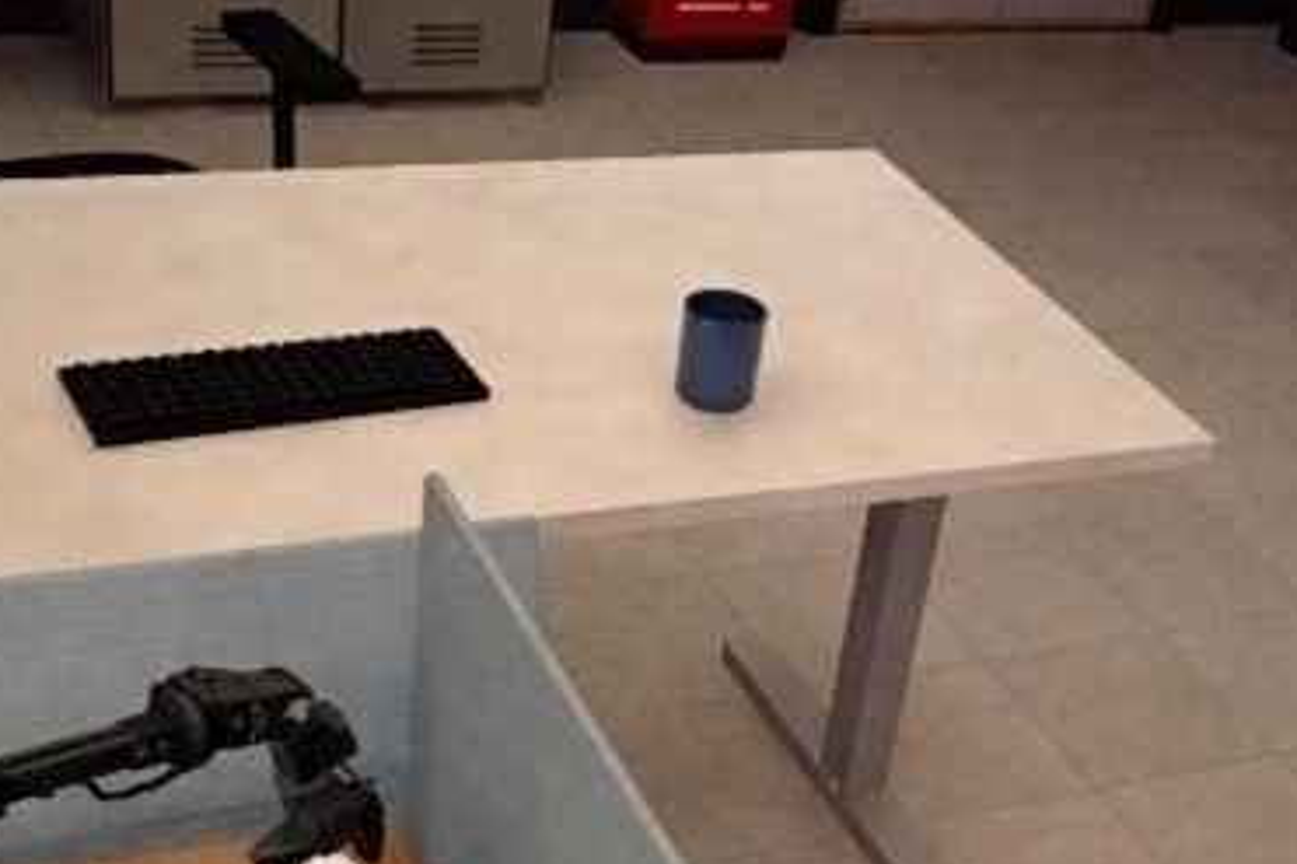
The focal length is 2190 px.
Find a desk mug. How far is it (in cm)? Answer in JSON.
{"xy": [704, 351], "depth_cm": 204.3}
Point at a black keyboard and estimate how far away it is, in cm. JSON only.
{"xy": [221, 383], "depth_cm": 194.7}
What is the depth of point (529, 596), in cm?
170.9
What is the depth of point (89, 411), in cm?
188.4
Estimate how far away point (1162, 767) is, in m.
2.979
